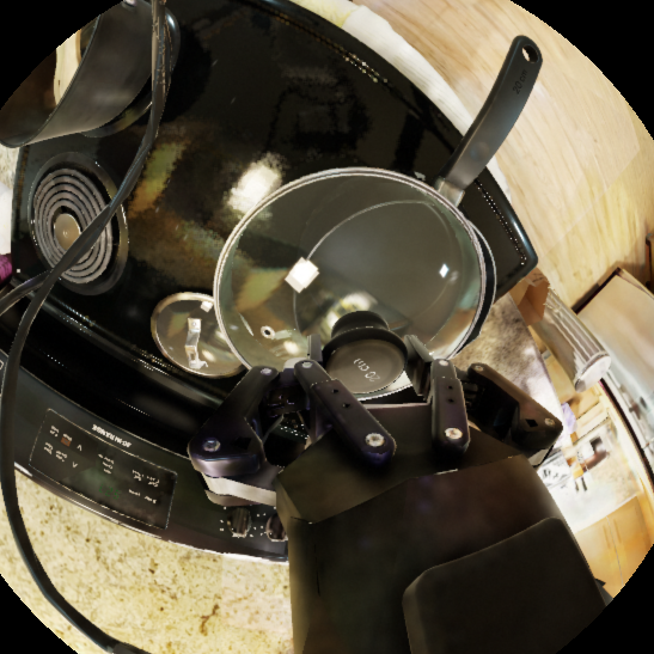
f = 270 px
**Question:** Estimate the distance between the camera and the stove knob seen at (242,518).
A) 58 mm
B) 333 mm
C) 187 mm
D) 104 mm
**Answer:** B

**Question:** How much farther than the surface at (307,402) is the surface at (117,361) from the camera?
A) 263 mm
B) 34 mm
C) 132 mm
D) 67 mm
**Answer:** A

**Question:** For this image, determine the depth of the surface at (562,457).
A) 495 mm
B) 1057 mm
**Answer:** B

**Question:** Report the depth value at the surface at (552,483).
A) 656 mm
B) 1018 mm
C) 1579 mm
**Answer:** B

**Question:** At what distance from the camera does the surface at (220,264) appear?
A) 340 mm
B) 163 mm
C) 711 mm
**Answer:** B

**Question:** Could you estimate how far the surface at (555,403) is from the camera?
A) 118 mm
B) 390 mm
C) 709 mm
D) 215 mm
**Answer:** C

